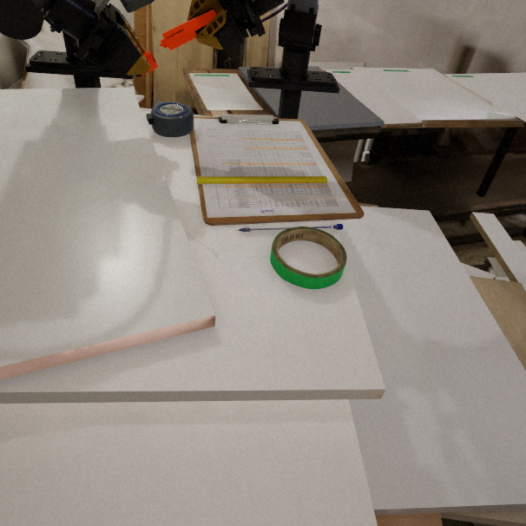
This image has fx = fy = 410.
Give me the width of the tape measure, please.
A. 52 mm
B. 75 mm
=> B
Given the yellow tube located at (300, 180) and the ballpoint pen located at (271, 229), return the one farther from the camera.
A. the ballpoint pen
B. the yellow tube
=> B
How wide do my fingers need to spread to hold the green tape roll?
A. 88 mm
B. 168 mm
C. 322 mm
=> A
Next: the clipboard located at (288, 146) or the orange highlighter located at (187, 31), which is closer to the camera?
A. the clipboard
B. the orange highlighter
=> B
